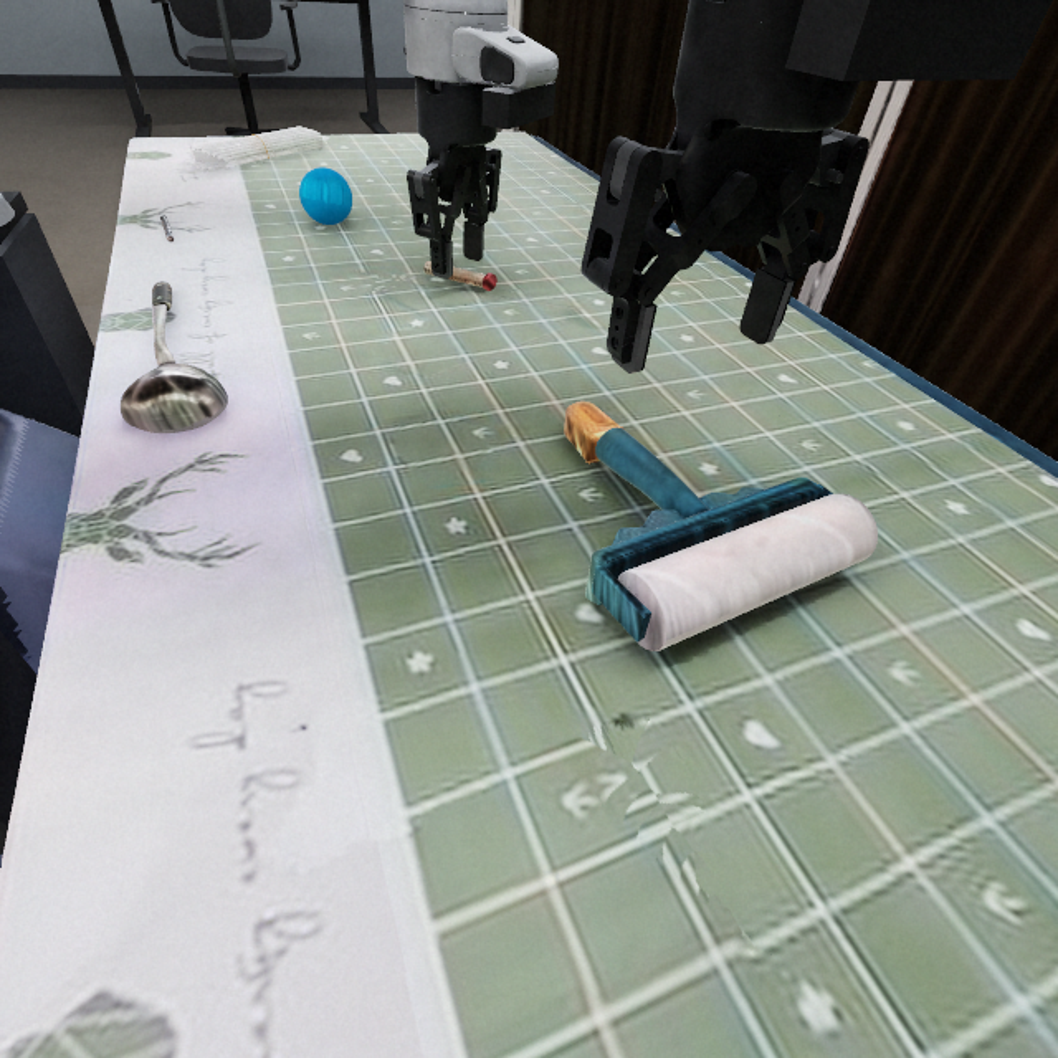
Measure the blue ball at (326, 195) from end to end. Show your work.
True size: about 6.2 cm
Edges: (299, 195), (352, 195)
Size in pixels = 352 - 299 = 53 px
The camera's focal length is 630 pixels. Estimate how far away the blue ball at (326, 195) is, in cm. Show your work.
Distance from the camera = focal length * true size / size in pixels = 630 * 6.2 / 53 = 73.7 cm
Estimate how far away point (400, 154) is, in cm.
106.4
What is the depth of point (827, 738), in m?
0.31
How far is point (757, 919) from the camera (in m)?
0.25
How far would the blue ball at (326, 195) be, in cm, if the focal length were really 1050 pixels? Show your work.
Distance from the camera = focal length * true size / size in pixels = 1050 * 6.2 / 53 = 122.8 cm
